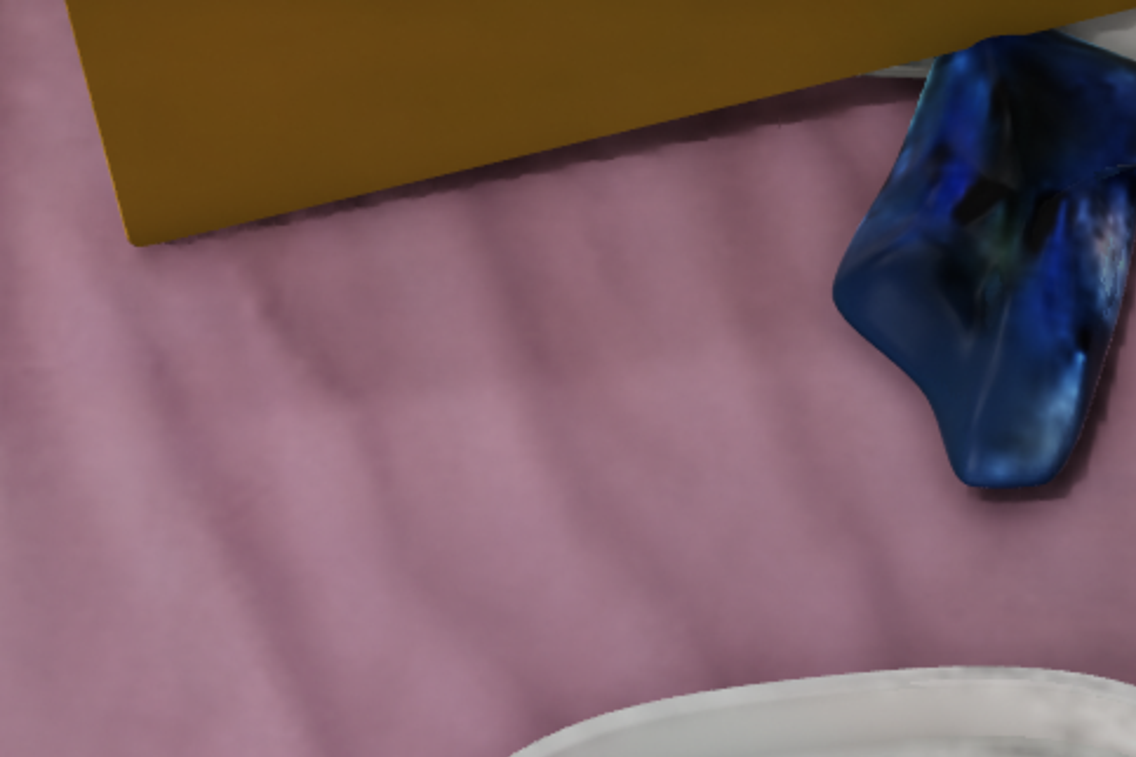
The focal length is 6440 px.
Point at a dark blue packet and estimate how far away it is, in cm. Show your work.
Position in the image: (1045, 163)
Edge pixels: (882, 187), (1119, 305)
Apparent size = sqrt((1119 - 882)^2 + (305 - 187)^2) = 265 px
Real size: about 5.6 cm
Depth = focal length * real size / apparent size = 6440 * 5.6 / 265 = 136.1 cm
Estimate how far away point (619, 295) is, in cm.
128.8
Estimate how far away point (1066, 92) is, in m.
1.299
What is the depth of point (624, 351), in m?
1.280
